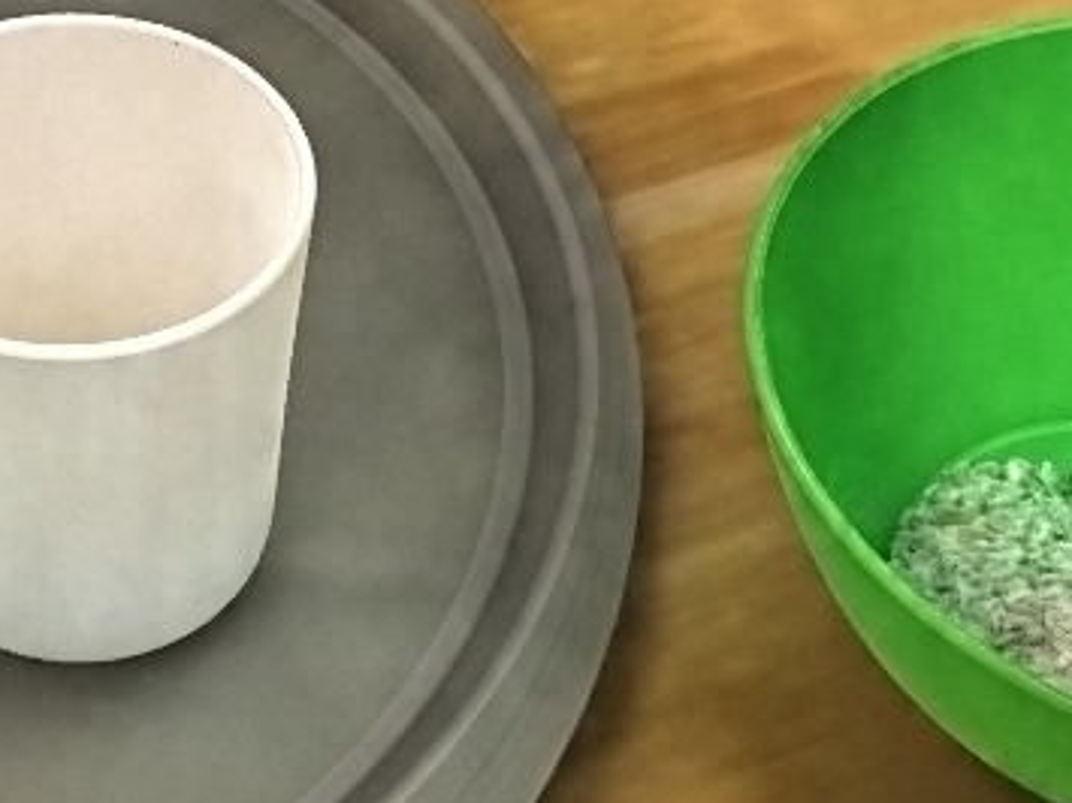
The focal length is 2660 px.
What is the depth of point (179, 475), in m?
0.401
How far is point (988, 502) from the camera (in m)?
0.464
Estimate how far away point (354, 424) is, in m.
0.475
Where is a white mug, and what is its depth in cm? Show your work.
Pixel: (25, 188)
Endpoints: (69, 15), (69, 661)
Span in pixels = 661 - 15 = 646 px
True span: about 10.2 cm
Distance from the camera = focal length * true span / span in pixels = 2660 * 10.2 / 646 = 42.0 cm
